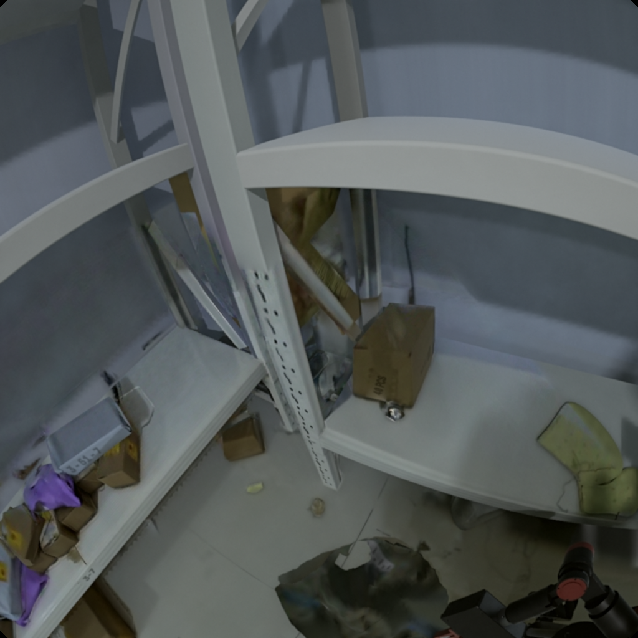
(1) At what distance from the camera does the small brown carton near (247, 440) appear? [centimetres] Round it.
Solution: Approx. 96 cm.
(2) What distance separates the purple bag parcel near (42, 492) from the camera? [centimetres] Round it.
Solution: Approx. 42 cm.
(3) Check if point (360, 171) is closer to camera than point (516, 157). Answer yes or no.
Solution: No.
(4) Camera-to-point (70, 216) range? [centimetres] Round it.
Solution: Approx. 32 cm.
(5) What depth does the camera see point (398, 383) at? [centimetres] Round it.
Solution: Approx. 64 cm.
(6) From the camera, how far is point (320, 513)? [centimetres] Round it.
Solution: Approx. 78 cm.
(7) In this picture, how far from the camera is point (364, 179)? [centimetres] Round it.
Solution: Approx. 24 cm.
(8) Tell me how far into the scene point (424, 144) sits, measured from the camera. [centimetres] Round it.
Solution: Approx. 20 cm.
